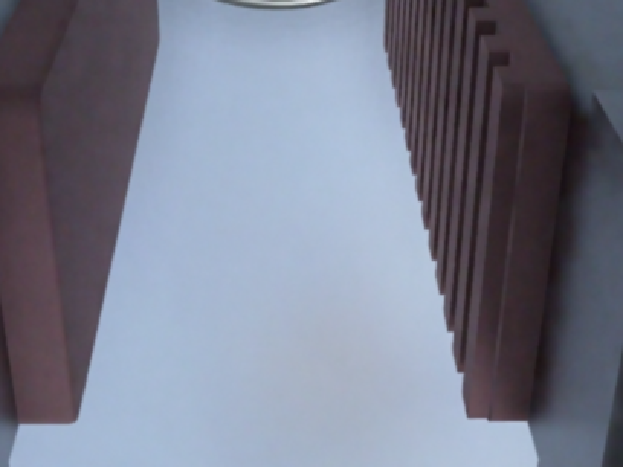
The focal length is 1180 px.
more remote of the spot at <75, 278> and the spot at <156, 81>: the spot at <156, 81>
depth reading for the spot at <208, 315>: 14.2 cm
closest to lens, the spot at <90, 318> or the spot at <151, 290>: the spot at <90, 318>
